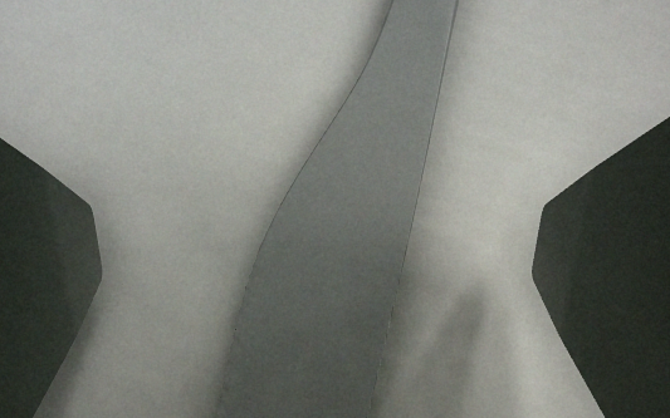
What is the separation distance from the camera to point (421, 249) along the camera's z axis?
0.119 meters

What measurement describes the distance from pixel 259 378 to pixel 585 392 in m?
0.049

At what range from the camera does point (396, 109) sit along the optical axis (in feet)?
0.405

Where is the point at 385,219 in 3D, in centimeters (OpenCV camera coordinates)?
(0.8, 0.2, 11.6)

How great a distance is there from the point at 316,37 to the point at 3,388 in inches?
3.31

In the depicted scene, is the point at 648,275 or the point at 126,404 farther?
the point at 126,404

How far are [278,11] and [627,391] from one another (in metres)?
0.091

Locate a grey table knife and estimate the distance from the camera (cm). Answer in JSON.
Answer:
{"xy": [360, 220], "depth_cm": 11.6}

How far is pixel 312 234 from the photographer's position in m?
0.115

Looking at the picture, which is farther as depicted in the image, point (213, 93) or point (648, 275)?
point (213, 93)

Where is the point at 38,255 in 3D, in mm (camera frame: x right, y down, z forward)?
(-33, 5, 79)

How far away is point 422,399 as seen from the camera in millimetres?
110

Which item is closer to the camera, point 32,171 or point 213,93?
point 32,171

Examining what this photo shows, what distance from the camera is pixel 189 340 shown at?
0.112 metres

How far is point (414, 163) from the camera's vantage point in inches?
4.72

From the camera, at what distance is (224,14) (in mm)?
135

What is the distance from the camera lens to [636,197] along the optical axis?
0.073 m

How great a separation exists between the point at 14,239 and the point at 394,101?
0.228 ft
